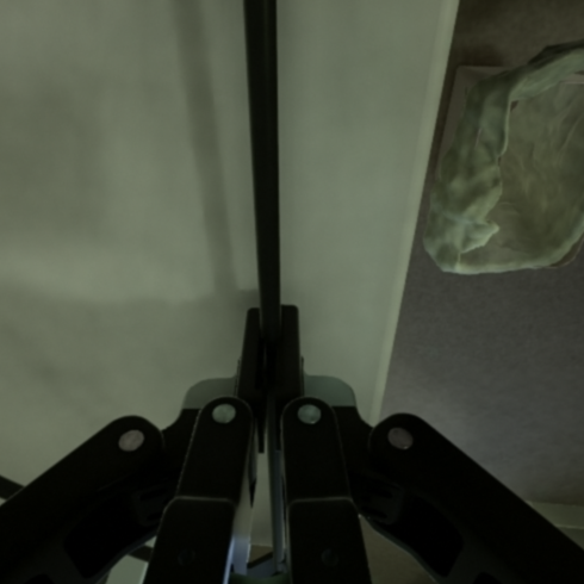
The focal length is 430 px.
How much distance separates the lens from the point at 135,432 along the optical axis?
0.289 feet

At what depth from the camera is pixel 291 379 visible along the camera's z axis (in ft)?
0.338

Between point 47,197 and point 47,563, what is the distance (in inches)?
3.80

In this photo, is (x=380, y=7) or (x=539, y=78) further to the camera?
(x=539, y=78)

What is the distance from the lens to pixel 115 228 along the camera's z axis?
5.16 inches

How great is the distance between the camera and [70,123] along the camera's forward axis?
0.114m

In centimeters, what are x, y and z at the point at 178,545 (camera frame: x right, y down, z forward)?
(-1.8, 3.9, 6.6)

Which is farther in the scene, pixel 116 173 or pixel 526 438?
pixel 526 438

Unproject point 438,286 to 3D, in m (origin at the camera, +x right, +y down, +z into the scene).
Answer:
(0.321, -0.011, 0.952)

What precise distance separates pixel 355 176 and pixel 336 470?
0.073 metres

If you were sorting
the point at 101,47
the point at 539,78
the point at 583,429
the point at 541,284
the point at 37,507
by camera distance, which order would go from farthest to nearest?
the point at 583,429, the point at 541,284, the point at 539,78, the point at 101,47, the point at 37,507

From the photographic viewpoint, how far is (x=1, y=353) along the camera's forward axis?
170 mm

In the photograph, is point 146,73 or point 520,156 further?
point 520,156

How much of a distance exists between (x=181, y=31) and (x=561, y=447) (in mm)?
1468

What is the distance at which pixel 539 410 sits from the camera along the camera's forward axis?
1.151 metres

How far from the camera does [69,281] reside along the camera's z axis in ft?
0.476

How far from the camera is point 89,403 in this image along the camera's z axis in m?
0.183

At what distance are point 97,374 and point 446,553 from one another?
13.9 cm

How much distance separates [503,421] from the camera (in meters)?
1.188

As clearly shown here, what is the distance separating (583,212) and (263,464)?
20.78 inches

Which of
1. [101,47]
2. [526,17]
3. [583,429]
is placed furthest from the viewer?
[583,429]

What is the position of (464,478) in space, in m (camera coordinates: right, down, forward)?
(0.032, 0.034, 0.080)
